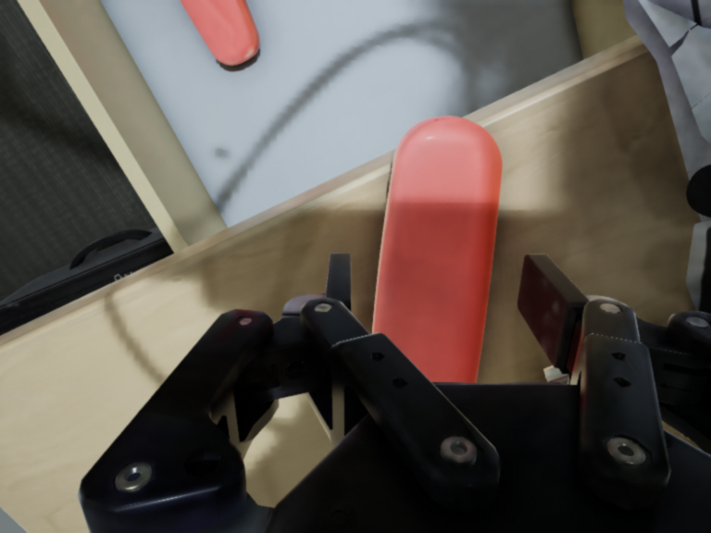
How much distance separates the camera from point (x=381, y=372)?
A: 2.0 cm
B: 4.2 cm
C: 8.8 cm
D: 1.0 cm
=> C
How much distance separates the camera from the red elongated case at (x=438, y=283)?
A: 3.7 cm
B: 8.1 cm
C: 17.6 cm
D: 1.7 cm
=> C
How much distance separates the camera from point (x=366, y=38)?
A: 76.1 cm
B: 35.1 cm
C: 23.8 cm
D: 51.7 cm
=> B
